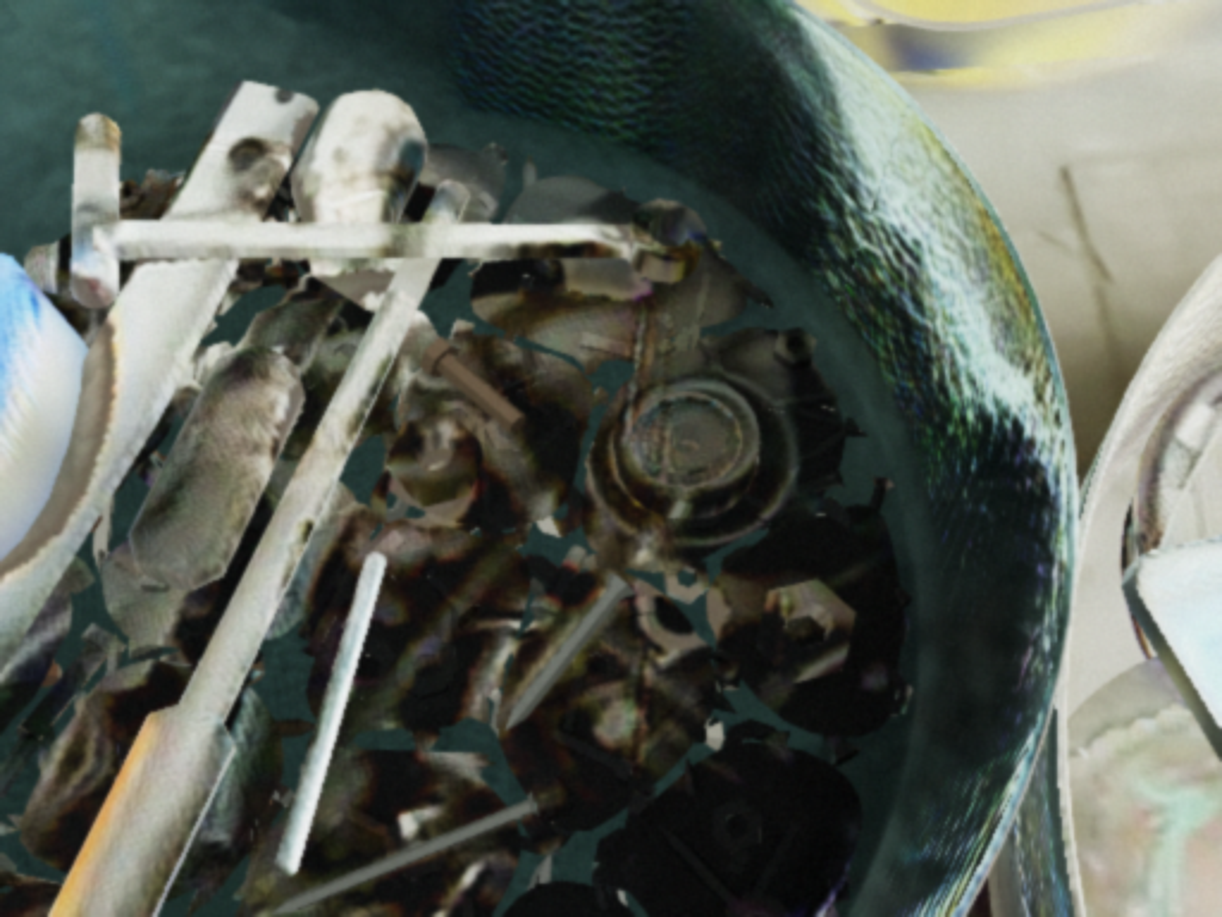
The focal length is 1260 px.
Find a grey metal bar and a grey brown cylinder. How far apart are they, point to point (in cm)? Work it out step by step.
Grey metal bar: pixel (91, 282), depth ≈ 27.9 cm
Grey brown cylinder: pixel (247, 409), depth ≈ 28.0 cm
Difference across the image ≈ 4.4 cm
Depth difference = 28.0 - 27.9 = 0.1 cm
Total distance = sqrt(difference across the image^2 + depth difference^2) = sqrt(4.4^2 + 0.1^2) = 4.4 cm
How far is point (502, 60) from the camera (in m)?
0.314
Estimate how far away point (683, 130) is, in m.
0.305
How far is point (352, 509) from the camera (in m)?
0.291
